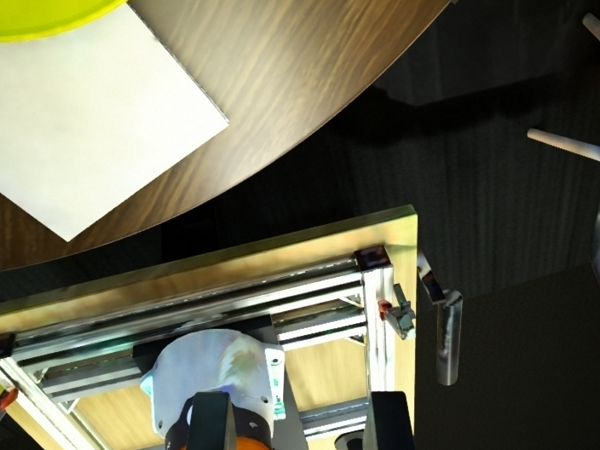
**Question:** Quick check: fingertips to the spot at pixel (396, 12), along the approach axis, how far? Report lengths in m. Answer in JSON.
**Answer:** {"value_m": 0.221}

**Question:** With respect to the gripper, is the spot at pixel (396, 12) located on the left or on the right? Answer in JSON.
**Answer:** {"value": "right"}

